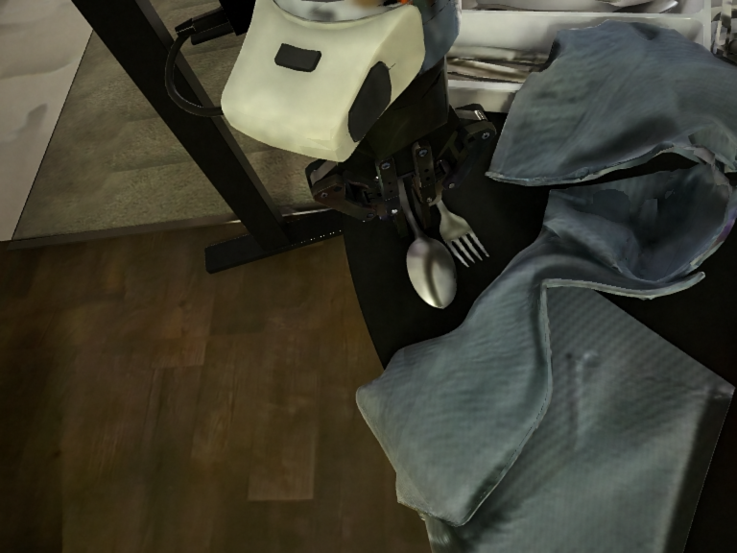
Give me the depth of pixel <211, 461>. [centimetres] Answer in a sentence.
In camera coordinates, pixel <211, 461> has a depth of 109.7 centimetres.
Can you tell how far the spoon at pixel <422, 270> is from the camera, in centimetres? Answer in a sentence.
Seen from the camera, the spoon at pixel <422, 270> lies at a depth of 37.2 centimetres.
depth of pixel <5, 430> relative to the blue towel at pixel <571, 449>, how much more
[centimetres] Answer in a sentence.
Relative to the blue towel at pixel <571, 449>, pixel <5, 430> is further back by 92.4 centimetres.
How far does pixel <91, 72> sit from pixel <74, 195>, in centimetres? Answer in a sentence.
The direct distance between pixel <74, 195> and pixel <91, 72> works out to 61.5 centimetres.
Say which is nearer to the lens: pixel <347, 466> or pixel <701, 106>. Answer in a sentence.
Between pixel <347, 466> and pixel <701, 106>, the one closer to the camera is pixel <701, 106>.
